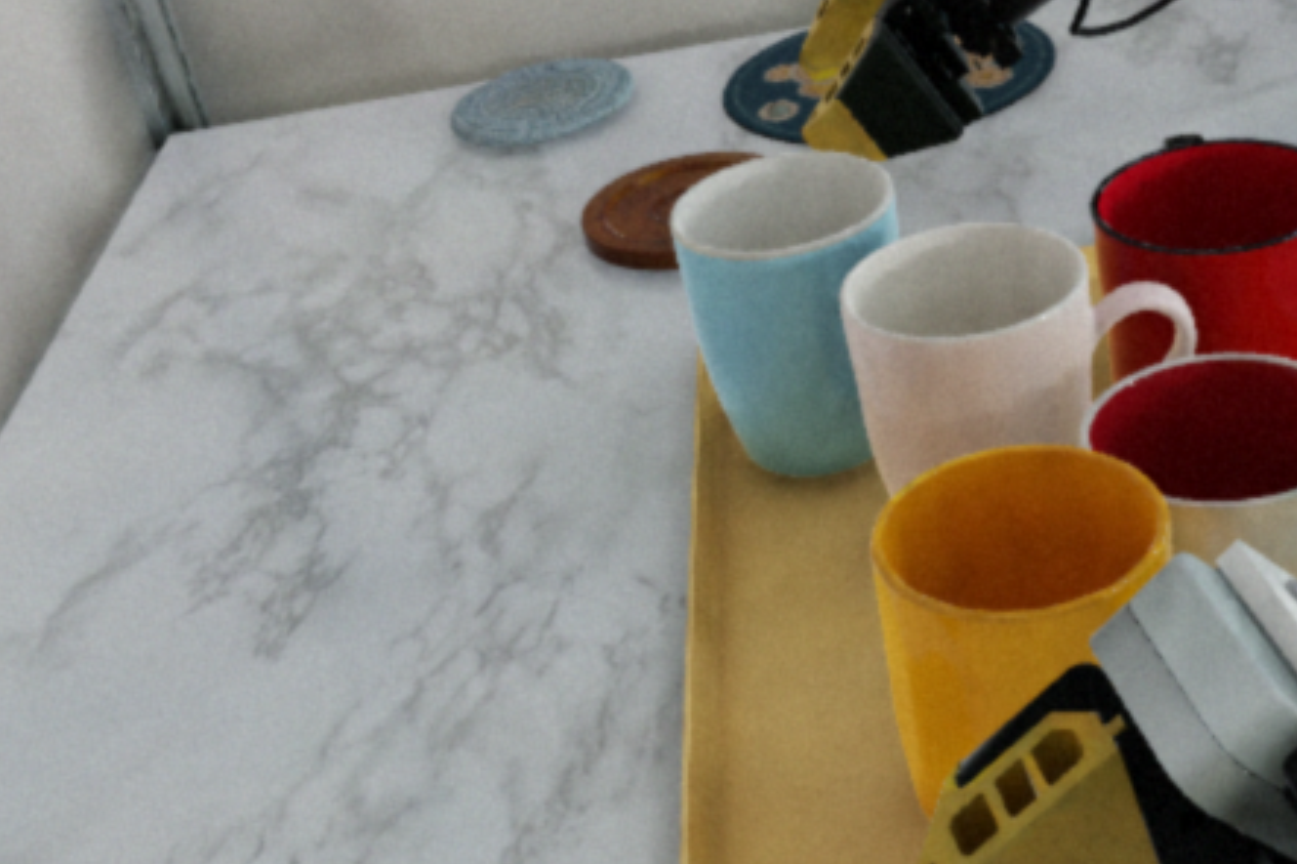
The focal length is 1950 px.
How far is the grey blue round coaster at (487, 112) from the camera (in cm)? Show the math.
Physical size ≈ 10.7 cm
Opposite edges: (451, 125), (635, 79)
Size in the image = √((635 − 451)² + (125 − 79)²) = 190 px
Distance = focal length × physical size / size in the image = 1950 × 10.7 / 190 = 109.8 cm
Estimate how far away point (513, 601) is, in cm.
71.8
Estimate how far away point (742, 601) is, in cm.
68.7
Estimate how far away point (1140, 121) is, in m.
0.973
